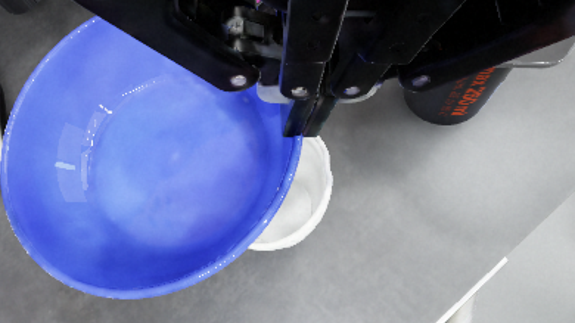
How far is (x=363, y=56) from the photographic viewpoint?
103 millimetres

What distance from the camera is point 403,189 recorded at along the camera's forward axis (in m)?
0.344

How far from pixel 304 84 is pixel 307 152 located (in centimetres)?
14.8

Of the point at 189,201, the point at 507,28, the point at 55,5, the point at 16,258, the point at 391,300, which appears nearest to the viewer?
the point at 507,28

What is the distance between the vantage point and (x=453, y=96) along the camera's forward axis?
1.024 ft

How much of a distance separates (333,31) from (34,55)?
450mm

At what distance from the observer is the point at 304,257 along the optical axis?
33.2cm

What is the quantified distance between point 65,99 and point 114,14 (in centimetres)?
14.3

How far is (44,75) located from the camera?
190 millimetres

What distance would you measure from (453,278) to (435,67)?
24.3 cm

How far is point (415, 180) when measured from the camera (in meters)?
0.345

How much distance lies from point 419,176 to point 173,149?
0.696 ft

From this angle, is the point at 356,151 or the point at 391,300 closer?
the point at 391,300

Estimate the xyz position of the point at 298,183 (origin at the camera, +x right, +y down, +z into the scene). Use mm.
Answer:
(7, 17, 321)

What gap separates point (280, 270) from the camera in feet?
1.082

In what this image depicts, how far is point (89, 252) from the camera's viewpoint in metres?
0.182

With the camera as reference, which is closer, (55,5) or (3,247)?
(3,247)

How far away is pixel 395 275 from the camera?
1.060ft

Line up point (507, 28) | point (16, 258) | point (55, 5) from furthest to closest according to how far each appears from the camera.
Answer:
point (55, 5)
point (16, 258)
point (507, 28)

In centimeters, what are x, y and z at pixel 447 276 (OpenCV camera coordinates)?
(11.4, 8.4, 32.1)

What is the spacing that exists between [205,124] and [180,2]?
126 millimetres

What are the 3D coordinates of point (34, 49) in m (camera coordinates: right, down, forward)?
(-0.283, -0.126, 0.425)

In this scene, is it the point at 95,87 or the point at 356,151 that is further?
the point at 356,151
